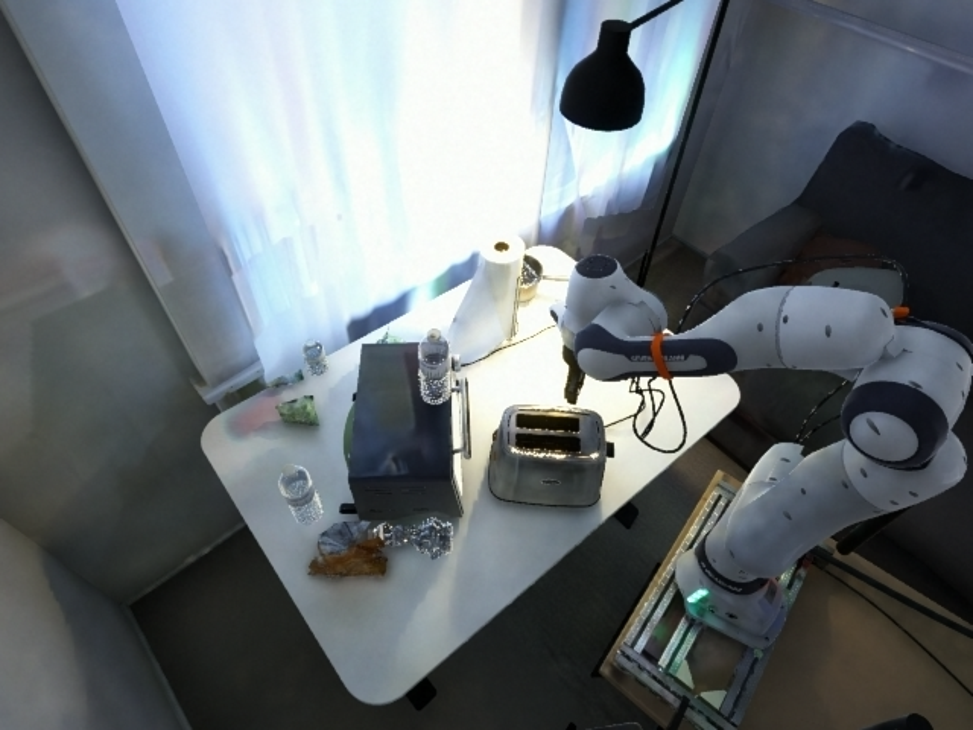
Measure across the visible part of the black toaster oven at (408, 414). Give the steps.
Physical span: about 39.5 cm
Edges: (402, 519), (413, 342)
Apparent span = sqrt((413 - 402)^2 + (519 - 342)^2) = 177 px
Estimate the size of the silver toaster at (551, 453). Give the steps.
Physical span: about 22.5 cm
Edges: (546, 506), (556, 406)
Apparent span = sqrt((556 - 546)^2 + (506 - 406)^2) = 100 px
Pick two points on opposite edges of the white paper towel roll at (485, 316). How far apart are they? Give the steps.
Physical span: about 35.8 cm
Edges: (469, 363), (515, 235)
Apparent span = sqrt((515 - 469)^2 + (363 - 235)^2) = 136 px
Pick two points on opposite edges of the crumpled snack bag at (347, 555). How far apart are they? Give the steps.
Physical span: about 10.9 cm
Edges: (347, 522), (347, 576)
Apparent span = 576 - 522 = 54 px
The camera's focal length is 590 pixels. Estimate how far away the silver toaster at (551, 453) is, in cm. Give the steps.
Distance from the camera = focal length * physical span / apparent span = 590 * 22.5 / 100 = 132.8 cm
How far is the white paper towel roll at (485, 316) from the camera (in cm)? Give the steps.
Distance from the camera = focal length * physical span / apparent span = 590 * 35.8 / 136 = 155.3 cm
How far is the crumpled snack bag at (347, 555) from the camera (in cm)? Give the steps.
Distance from the camera = focal length * physical span / apparent span = 590 * 10.9 / 54 = 119.1 cm
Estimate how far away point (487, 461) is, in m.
1.406
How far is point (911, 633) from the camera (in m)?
1.240
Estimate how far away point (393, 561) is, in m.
1.245
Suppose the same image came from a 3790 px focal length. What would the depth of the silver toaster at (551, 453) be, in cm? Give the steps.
Distance from the camera = focal length * physical span / apparent span = 3790 * 22.5 / 100 = 852.8 cm
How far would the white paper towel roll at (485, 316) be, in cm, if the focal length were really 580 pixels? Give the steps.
Distance from the camera = focal length * physical span / apparent span = 580 * 35.8 / 136 = 152.7 cm
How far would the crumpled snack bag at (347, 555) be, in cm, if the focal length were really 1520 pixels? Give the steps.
Distance from the camera = focal length * physical span / apparent span = 1520 * 10.9 / 54 = 306.8 cm
